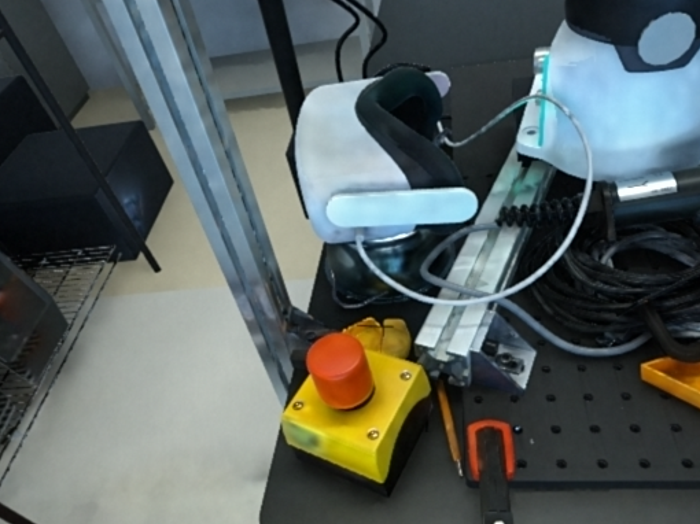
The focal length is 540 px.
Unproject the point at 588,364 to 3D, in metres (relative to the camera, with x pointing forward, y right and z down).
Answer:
(0.383, 0.178, 0.077)

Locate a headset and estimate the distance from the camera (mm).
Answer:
[371, 177], 407 mm

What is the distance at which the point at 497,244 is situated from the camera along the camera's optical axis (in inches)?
17.26

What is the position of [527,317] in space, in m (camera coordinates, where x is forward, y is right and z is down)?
(0.389, 0.133, 0.043)

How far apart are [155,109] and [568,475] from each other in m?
0.333

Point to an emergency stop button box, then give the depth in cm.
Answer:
[361,403], 33.9 cm

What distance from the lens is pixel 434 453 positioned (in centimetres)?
36.8

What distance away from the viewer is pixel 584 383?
372 millimetres

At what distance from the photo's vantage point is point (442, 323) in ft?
1.273

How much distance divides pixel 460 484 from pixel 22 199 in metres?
1.749

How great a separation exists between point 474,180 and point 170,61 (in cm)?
35.9

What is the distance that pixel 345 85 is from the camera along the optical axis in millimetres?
492

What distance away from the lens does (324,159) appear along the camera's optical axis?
417 millimetres

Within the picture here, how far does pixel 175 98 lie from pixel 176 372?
1234 mm

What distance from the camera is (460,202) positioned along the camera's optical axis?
0.394m

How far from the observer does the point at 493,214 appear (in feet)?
1.534
